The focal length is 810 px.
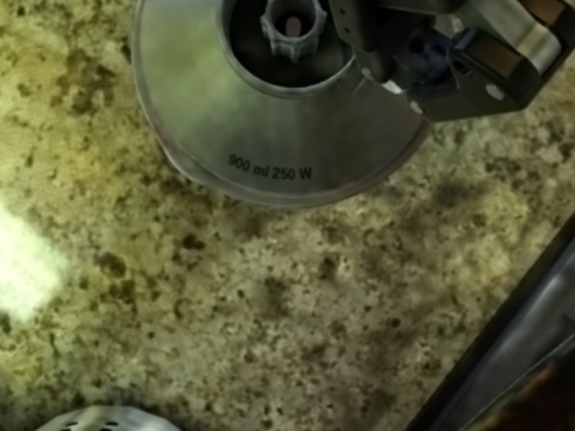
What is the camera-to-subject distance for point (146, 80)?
1.078 ft

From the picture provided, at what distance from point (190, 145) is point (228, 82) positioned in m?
0.04

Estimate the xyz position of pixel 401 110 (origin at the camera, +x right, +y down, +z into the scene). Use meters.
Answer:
(0.045, -0.042, 0.321)

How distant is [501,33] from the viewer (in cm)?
19.3

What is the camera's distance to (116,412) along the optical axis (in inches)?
15.51

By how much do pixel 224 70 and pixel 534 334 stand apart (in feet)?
0.67

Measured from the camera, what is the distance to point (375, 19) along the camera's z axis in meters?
0.22

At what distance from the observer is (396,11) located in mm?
223

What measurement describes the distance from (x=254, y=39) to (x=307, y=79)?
26 millimetres

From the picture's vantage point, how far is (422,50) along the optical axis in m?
0.24

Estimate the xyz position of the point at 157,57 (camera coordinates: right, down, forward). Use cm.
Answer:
(-5.2, -6.3, 32.3)

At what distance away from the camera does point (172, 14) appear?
1.036 ft

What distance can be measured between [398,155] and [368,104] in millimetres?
41

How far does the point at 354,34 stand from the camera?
22.1 cm

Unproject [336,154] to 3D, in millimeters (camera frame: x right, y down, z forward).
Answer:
(19, -24, 319)

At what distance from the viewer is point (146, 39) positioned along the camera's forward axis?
12.83 inches
